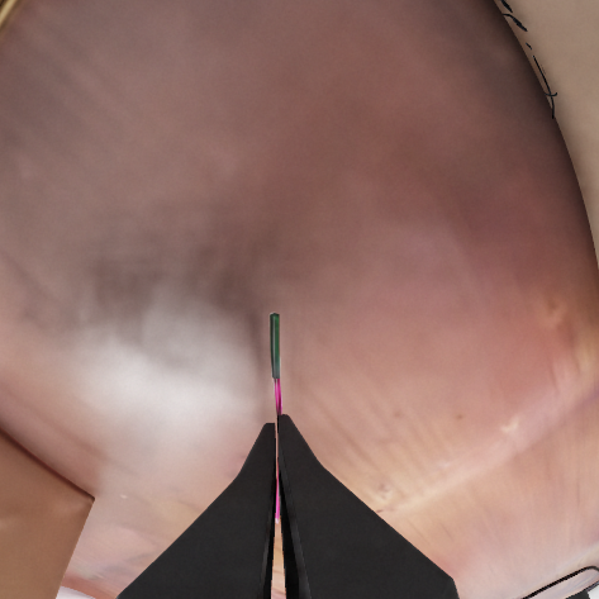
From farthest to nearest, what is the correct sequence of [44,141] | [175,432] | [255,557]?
[175,432]
[44,141]
[255,557]

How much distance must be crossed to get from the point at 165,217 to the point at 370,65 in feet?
0.227

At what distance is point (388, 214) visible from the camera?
0.102 metres

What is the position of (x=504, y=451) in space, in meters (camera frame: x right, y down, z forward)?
(0.098, 0.067, 0.148)

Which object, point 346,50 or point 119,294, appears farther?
point 119,294

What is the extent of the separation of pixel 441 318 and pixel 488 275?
0.070 ft

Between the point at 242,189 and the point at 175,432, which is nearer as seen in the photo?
the point at 242,189

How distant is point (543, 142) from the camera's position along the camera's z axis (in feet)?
0.313

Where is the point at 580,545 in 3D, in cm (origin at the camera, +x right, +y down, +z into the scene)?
(26.8, 20.7, 22.3)

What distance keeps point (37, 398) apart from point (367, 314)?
0.415ft

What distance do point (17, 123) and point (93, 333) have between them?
0.237 ft

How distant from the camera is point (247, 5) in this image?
7.6 cm

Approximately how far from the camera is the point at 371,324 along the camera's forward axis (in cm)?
11.6

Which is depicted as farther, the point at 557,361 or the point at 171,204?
the point at 557,361

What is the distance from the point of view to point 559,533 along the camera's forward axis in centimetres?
20.1

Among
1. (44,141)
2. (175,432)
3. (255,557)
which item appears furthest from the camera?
(175,432)

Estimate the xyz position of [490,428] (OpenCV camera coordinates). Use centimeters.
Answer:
(8.3, 5.2, 14.0)

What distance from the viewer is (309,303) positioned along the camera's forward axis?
0.364ft

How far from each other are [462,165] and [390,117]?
0.025 meters

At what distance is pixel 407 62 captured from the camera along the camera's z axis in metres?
0.086

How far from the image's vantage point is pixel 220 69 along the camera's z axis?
0.083 m

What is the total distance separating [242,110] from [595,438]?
0.228 meters

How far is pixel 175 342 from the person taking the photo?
4.43 inches
